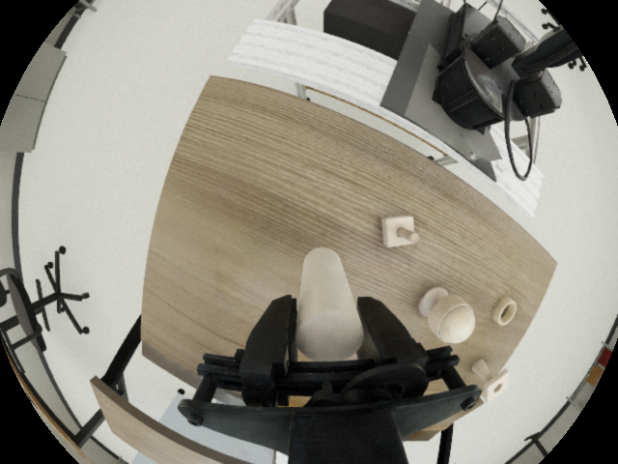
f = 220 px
<question>Is the spot at pixel (x=404, y=197) nearer than 37 centimetres to the camera or not? True or false?</question>
<answer>True</answer>
<question>What's the spatial distance between the spot at pixel (x=404, y=197) and the wooden ball at (x=451, y=331)?</question>
<answer>14.6 centimetres</answer>
<question>Looking at this photo, what's the depth of the wooden square plate at (x=504, y=375)?</question>
<answer>18.9 centimetres</answer>
<question>dist the wooden square plate at (x=504, y=375) to the spot at pixel (x=418, y=107)?</question>
<answer>38.6 centimetres</answer>
<question>Let me know the depth of the wooden ball at (x=451, y=331).</question>
<answer>17.0 centimetres</answer>
